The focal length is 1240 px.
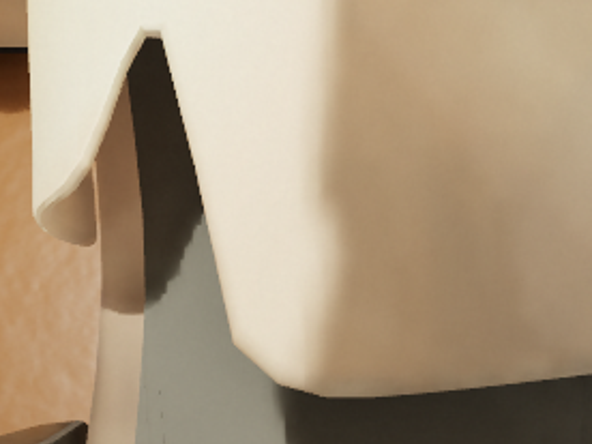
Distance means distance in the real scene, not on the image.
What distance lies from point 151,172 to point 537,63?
0.154 feet

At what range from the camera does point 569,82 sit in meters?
0.085

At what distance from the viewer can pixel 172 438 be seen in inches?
4.09

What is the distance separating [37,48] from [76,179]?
0.062 ft

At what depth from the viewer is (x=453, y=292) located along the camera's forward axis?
7.4 centimetres

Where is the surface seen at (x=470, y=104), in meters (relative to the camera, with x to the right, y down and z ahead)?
(0.012, -0.008, 0.084)

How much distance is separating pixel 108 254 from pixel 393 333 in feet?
0.162

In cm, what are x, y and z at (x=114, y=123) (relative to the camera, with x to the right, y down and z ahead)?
(-1.8, -1.0, 12.5)

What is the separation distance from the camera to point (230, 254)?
0.257 ft

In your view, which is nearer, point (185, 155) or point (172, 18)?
point (172, 18)

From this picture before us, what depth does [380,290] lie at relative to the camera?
75 mm

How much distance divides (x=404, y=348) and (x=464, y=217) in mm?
10

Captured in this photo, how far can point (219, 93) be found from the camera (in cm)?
8.7

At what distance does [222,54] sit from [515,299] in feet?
0.095

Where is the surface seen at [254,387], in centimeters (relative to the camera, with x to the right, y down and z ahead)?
(-0.4, 1.4, 10.7)

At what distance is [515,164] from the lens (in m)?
0.080

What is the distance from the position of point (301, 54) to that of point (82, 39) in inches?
0.80

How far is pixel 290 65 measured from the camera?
8.7cm

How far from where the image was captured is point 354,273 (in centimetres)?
7.5
